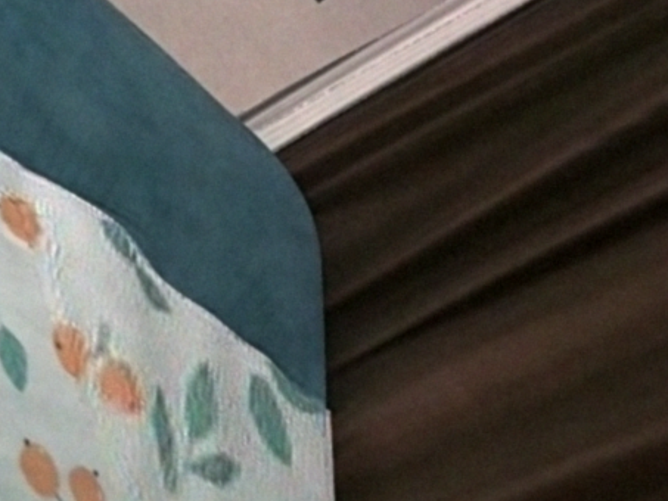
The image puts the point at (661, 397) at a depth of 68 centimetres.
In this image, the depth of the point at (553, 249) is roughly 74 centimetres.
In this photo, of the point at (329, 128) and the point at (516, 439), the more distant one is the point at (329, 128).
